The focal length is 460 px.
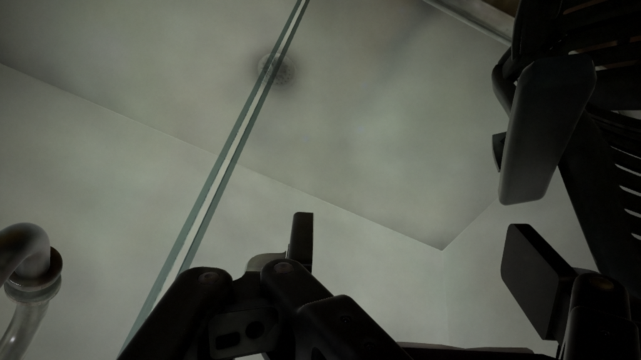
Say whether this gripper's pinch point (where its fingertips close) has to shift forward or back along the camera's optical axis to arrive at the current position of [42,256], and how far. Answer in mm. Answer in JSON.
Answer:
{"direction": "forward", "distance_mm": 98}

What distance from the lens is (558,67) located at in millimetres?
301

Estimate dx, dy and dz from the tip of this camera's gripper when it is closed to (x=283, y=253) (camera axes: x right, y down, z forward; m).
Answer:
(-0.043, 0.002, -0.035)

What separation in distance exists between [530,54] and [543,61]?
328mm

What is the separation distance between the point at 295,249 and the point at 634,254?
0.384 meters

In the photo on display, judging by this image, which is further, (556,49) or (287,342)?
(556,49)

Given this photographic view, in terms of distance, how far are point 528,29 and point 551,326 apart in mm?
546

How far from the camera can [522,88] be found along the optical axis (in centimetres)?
31.3

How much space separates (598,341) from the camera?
89 mm

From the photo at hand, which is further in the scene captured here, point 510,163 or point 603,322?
point 510,163

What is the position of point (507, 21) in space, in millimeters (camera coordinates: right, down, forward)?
(429, -364, 1053)

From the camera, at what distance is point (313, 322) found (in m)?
0.093

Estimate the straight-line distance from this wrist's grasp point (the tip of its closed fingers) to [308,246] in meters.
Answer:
0.051

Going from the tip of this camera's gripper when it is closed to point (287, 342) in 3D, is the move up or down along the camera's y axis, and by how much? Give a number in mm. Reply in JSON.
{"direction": "down", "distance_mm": 22}

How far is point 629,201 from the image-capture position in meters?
0.430

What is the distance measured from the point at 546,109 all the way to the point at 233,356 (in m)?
0.290

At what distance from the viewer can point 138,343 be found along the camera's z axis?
0.089m

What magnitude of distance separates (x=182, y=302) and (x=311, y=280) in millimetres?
31

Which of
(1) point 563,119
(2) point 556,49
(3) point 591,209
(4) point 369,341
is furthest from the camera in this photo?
(2) point 556,49

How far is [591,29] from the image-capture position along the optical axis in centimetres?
59.4

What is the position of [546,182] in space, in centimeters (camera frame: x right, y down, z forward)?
(22.2, 0.3, 45.1)

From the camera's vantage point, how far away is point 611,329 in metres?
0.093

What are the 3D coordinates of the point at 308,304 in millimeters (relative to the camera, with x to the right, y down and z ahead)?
(-2, 27, 98)

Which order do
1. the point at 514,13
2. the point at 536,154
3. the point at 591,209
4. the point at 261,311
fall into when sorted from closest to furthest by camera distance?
the point at 261,311 → the point at 536,154 → the point at 591,209 → the point at 514,13

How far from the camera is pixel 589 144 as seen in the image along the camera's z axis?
1.467 ft

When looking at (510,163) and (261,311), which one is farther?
(510,163)

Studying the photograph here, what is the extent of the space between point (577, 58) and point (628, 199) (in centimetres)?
20.3
